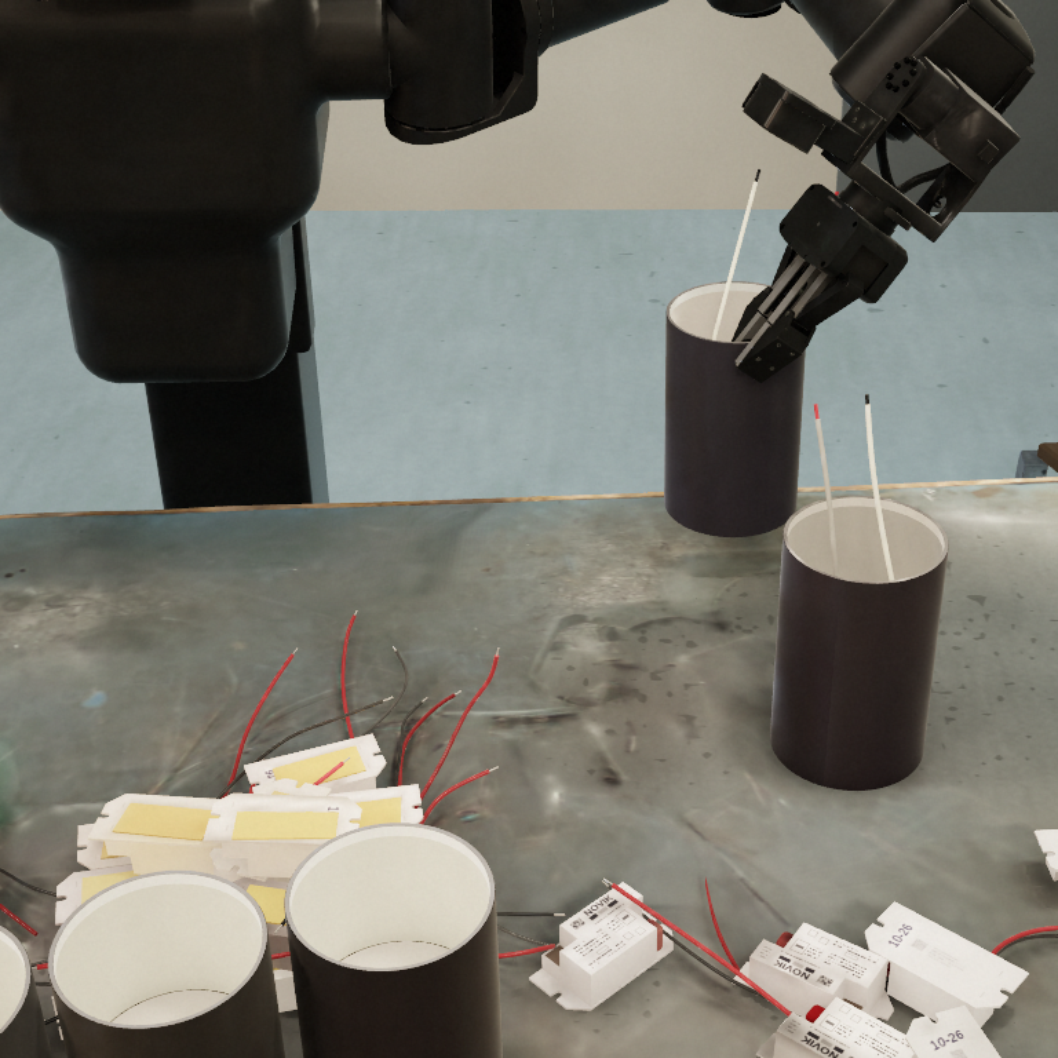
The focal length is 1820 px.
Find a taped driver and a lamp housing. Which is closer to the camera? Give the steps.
Taped driver: pixel (387, 812), depth ≈ 115.5 cm
Lamp housing: pixel (430, 905), depth ≈ 96.7 cm
Comparison: 96.7 < 115.5
Closer to the camera: lamp housing
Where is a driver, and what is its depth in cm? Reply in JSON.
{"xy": [818, 967], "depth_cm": 103.6}
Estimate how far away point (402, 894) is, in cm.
96.6
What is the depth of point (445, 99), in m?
1.393
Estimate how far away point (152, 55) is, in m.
1.332
